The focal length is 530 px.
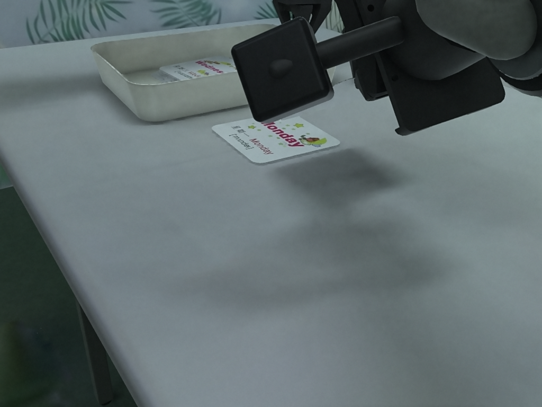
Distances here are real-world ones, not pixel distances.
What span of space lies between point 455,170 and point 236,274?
24.6 cm

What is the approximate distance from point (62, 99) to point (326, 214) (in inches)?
14.35

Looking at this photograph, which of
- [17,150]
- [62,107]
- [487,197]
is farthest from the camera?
[62,107]

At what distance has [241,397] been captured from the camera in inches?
10.24

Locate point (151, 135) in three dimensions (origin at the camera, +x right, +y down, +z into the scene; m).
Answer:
(-0.119, -0.068, 0.527)

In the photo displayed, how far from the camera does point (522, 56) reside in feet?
0.634

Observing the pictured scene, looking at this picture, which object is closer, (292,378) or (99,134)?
(292,378)

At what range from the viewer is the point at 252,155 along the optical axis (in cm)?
48.9

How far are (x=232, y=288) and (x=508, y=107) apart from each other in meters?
0.459

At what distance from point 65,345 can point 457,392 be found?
3.890 feet

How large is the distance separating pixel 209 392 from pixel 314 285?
10.2 centimetres

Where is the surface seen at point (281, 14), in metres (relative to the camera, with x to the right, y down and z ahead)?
(0.014, -0.250, 0.703)

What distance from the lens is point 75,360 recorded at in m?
1.232

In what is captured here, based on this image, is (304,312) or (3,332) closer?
(304,312)

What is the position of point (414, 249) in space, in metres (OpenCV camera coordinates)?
(0.101, 0.032, 0.373)

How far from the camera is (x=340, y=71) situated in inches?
28.79

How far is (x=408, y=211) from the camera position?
1.366ft

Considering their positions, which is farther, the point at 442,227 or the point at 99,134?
the point at 99,134

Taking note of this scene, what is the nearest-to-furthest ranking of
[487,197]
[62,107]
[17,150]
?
1. [487,197]
2. [17,150]
3. [62,107]

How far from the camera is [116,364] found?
288 mm

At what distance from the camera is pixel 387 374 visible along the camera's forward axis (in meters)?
0.275

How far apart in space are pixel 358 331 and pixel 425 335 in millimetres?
38

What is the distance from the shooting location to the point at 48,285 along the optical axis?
4.769ft
